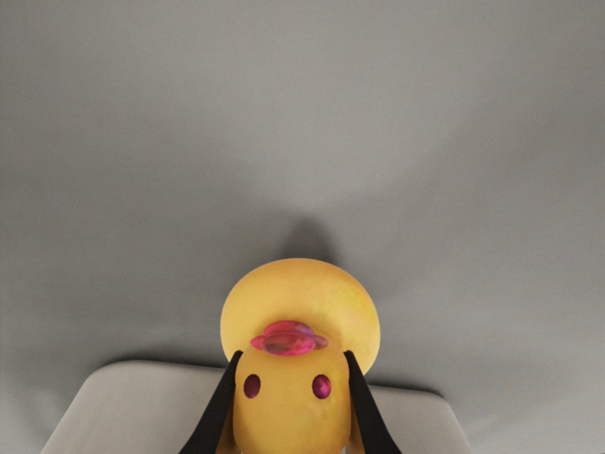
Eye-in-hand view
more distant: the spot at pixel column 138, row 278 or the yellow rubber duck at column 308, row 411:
the spot at pixel column 138, row 278
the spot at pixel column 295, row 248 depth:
5.6 inches
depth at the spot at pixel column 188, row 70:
3.7 inches
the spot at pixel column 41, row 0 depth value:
3.3 inches
